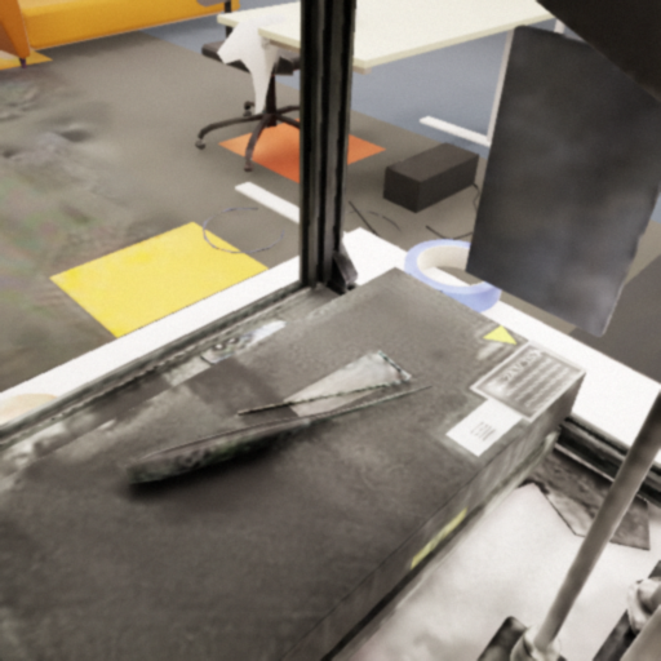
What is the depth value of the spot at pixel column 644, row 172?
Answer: 153 mm.
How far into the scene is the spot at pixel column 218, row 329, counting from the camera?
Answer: 548 mm.
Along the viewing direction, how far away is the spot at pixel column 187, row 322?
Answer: 601 mm.
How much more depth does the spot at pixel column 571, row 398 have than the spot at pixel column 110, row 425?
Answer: 63 mm.
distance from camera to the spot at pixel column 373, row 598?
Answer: 343 mm.
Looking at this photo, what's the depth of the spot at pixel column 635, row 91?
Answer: 147 mm.
